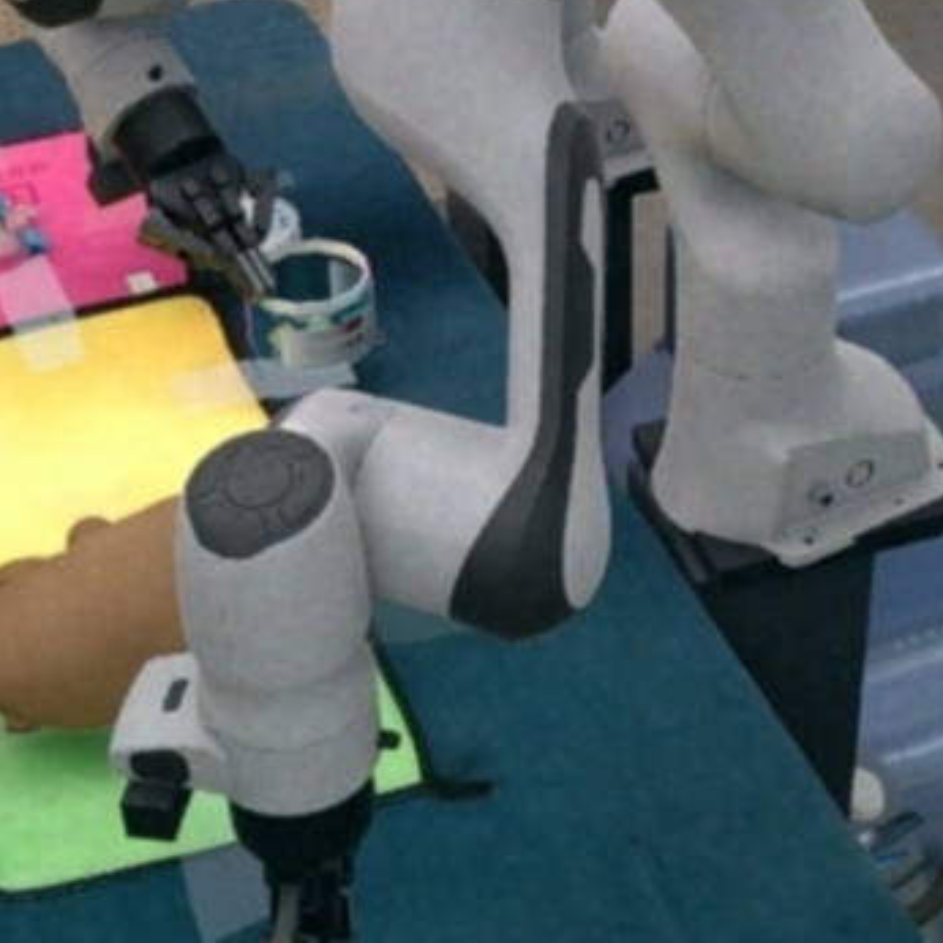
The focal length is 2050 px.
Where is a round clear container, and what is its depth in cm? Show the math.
Position in the image: (303, 328)
Edge pixels: (245, 310), (373, 300)
Size in the image = √((373 - 245)² + (310 - 300)²) = 128 px
Actual size ≈ 10.0 cm
Distance = focal length · actual size / size in the image = 2050 · 10.0 / 128 = 160.2 cm
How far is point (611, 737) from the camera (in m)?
1.337
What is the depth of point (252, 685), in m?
0.937
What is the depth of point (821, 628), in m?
1.523
